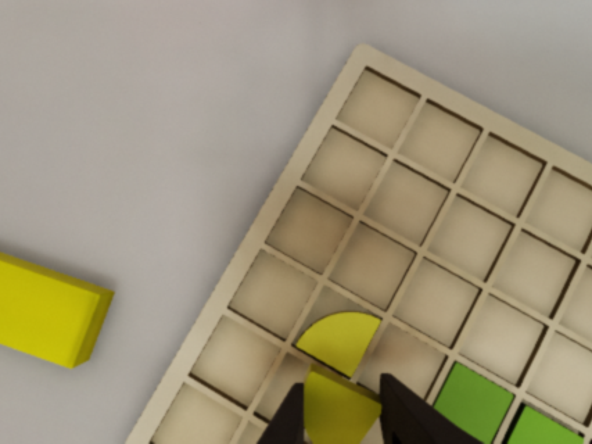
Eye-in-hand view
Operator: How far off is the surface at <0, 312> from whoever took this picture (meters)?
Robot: 0.125
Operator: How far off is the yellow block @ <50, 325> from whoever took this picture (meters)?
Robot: 0.123
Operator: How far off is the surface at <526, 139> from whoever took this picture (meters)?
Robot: 0.123
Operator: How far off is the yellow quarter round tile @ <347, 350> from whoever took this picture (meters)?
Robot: 0.118
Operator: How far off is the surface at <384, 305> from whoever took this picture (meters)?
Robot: 0.123
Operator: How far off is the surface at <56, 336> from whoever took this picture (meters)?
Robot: 0.123
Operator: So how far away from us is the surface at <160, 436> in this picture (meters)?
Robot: 0.123
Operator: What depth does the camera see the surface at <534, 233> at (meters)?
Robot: 0.119
